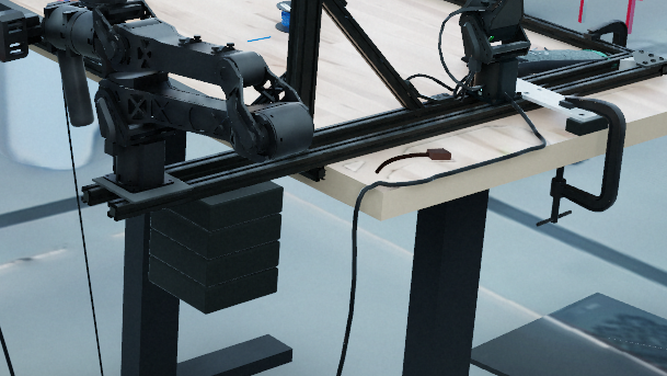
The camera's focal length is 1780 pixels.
The distance from the camera to the point at (x=179, y=145) is 3.3 metres.
In camera coordinates, the point at (x=489, y=109) has a depth of 2.6 metres.
In this image, the depth of the point at (x=182, y=88) is roughly 2.5 metres.
Of the point at (x=470, y=191) and the point at (x=443, y=38), the lower depth value goes to the point at (x=470, y=191).
From the lens, the point at (x=655, y=134) is about 2.7 metres away.
The real-world distance between the point at (x=655, y=134) and the point at (x=544, y=127) is approximately 0.2 metres.
In this image, the depth of the point at (x=544, y=127) is roughly 2.6 metres.
